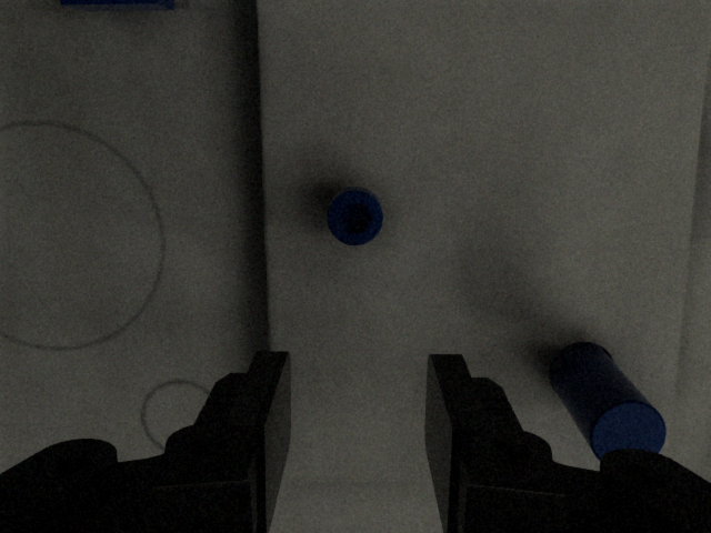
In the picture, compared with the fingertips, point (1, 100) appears higher.
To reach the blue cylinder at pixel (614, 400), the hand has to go right.
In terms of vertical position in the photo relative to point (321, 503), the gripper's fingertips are further up.
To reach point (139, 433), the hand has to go left.
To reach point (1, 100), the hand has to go left.
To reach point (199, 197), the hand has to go left.
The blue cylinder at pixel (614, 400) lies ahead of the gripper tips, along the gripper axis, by 0.006 meters.
